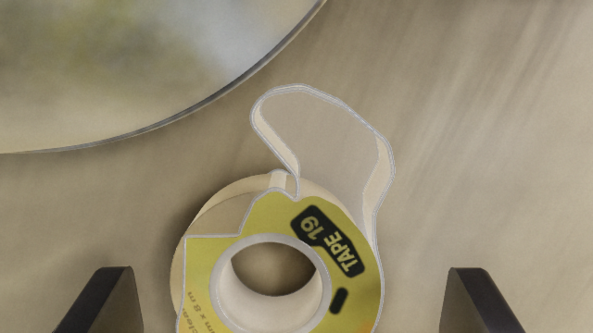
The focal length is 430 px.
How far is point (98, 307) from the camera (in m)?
0.076
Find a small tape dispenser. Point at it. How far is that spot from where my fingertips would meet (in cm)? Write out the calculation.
Where the fingertips would meet: pixel (292, 282), depth ≈ 10.0 cm
Small tape dispenser: pixel (321, 133), depth ≈ 9.3 cm
Ahead = object depth - fingertip depth = 9.3 - 10.0 = -0.7 cm
Right of the fingertips ≈ 0.6 cm
Down from the fingertips ≈ -3.4 cm
Total distance = sqrt(ahead^2 + right^2 + down^2) = sqrt((-0.7)^2 + 0.6^2 + (-3.4)^2) = 3.5 cm
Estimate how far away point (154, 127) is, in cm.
7.7
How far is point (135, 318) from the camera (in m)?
0.092
